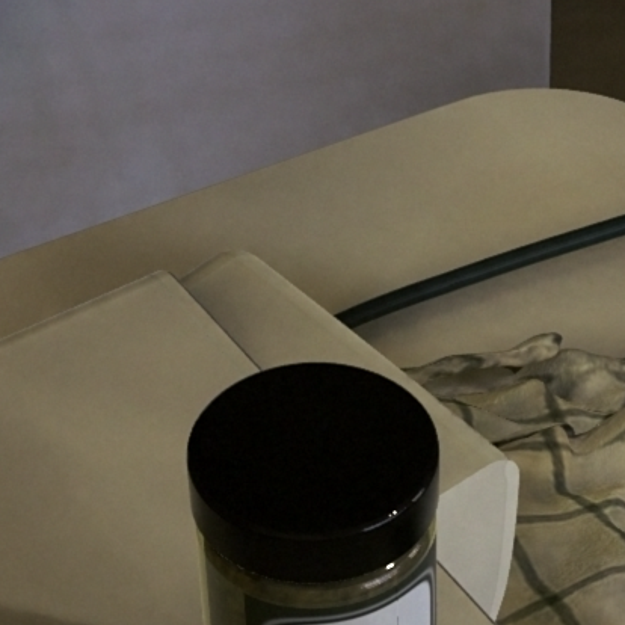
Q: In this photo, does the spot at 421,332 lie less than 20in from the point the shot was taken from? Return a boolean.
A: false
Q: is the spot at 423,299 more distant from the lens than the spot at 483,544
Return a boolean.
A: true
Q: Relative to the camera, is the spot at 399,32 nearer than the spot at 340,403? Return a boolean.
A: false
Q: What distance is the spot at 465,174 from the camera at? (Unit: inches) Number only.
A: 46.0
Q: Estimate the distance between the camera and the spot at 535,183. (Unit: inches) Number only.
A: 45.8
Q: Find the real distance, not the image one, between the spot at 535,183 and the spot at 340,403. (Unit: inches) Number only.
A: 26.5
Q: If I drew a straight line from the spot at 399,32 to the spot at 483,544, how long would it be? (Unit: inches) Number only.
A: 53.8
